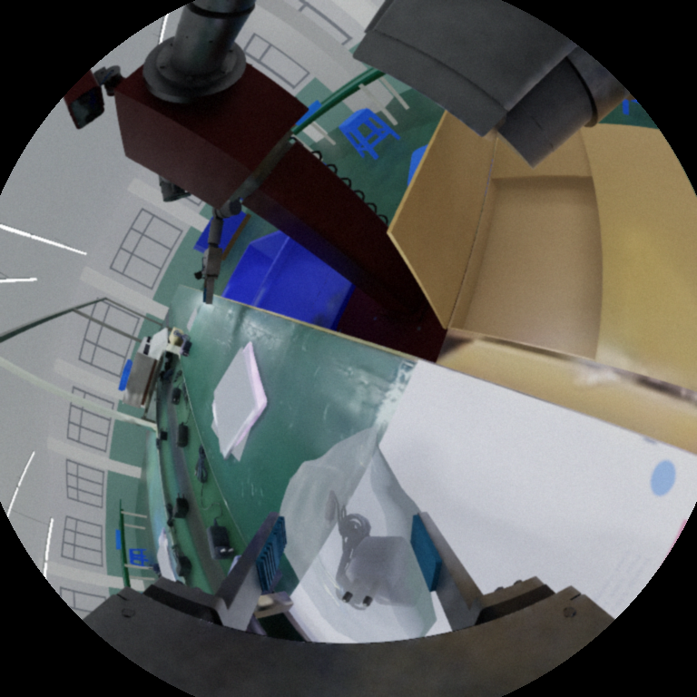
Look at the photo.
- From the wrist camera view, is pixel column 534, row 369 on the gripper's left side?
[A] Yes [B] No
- [B]
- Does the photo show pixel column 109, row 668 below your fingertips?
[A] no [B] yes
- [B]
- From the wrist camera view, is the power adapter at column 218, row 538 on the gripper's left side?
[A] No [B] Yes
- [B]
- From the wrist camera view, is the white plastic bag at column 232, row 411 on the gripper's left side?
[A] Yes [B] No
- [A]
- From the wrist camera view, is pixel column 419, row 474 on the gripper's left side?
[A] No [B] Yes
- [A]
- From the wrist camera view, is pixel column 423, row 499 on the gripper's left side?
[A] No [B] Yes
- [A]
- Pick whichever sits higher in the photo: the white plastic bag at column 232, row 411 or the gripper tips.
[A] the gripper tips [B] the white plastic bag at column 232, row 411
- [B]
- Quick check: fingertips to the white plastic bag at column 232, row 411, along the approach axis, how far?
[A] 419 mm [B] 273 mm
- [B]
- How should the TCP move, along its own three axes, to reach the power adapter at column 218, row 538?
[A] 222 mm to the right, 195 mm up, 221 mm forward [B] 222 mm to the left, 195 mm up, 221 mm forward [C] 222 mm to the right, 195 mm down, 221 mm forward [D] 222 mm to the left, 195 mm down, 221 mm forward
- [D]
